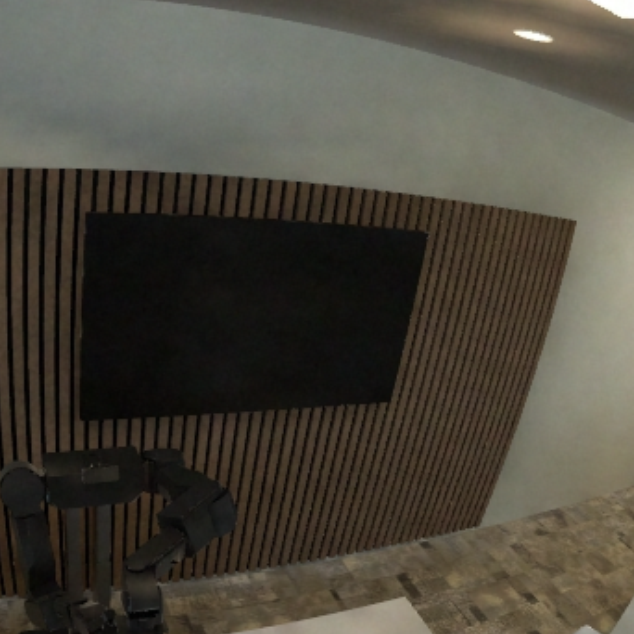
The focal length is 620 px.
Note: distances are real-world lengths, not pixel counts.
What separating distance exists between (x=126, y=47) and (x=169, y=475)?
1.437 metres

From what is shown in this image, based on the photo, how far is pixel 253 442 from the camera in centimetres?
273.9

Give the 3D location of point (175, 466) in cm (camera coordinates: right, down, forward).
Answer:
(-36.7, 39.1, 156.0)

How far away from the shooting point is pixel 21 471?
4.592 feet

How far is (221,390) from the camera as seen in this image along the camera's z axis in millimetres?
2519

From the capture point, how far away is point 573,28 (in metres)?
1.331

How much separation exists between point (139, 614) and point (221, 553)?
6.379 ft

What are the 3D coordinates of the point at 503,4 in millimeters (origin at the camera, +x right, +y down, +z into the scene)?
(449, -717, 1280)

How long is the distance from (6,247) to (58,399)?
2.140 feet

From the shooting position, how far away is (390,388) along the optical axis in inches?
115.13

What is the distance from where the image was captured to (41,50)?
181.1 cm

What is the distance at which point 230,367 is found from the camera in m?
2.500

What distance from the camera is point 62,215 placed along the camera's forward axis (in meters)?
2.038

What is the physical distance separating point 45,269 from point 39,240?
0.110 metres

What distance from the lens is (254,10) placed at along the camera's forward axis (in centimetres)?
198.5

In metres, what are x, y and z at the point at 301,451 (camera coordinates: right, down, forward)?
(-0.069, 0.632, 2.882)

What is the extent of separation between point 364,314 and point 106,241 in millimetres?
1149
